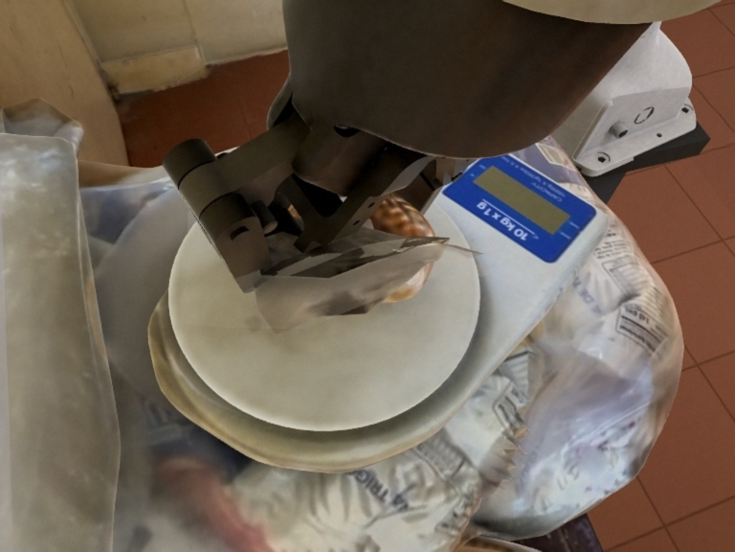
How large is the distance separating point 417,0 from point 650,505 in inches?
52.36

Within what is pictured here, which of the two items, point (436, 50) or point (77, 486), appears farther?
point (77, 486)

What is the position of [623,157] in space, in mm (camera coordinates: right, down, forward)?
(273, -126, 617)

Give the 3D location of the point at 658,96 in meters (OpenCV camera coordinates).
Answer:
(0.297, -0.183, 0.589)

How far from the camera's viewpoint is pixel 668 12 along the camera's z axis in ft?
0.269

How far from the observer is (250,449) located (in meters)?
0.243

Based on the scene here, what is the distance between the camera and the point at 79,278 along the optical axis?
0.269 metres

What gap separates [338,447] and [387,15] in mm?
185

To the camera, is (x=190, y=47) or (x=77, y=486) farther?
(x=190, y=47)

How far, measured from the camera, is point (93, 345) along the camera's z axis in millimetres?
261

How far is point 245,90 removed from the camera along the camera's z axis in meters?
1.740

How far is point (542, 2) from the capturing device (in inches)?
3.03

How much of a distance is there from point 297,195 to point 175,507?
0.195 m

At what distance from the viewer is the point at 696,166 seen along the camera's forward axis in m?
1.622

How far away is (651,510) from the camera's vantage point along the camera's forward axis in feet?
3.853

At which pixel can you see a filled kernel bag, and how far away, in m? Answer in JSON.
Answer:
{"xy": [274, 318], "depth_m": 0.146}

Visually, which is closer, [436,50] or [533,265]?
[436,50]

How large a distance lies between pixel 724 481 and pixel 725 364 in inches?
10.63
